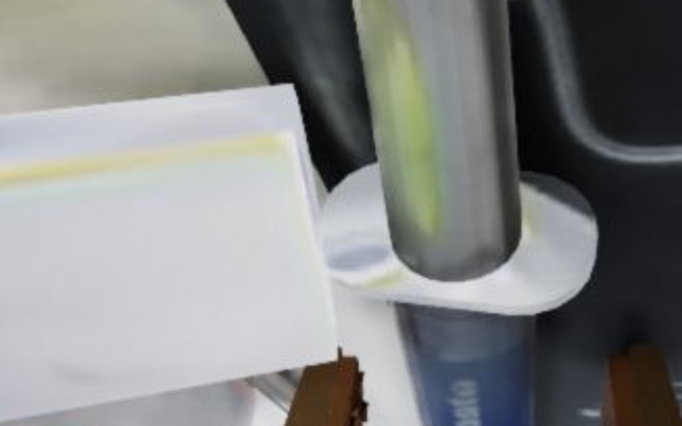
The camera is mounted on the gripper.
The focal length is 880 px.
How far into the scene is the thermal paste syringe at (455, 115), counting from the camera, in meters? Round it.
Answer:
Approximately 0.07 m.
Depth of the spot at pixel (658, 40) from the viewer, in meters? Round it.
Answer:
About 0.08 m from the camera.
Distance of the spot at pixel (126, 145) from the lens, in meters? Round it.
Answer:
It's about 0.08 m away.
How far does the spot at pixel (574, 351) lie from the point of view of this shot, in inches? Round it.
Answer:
Its depth is about 5 in.
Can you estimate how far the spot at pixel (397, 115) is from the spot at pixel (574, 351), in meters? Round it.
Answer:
Close to 0.06 m.
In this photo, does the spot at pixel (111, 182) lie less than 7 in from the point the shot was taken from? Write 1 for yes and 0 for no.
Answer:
1
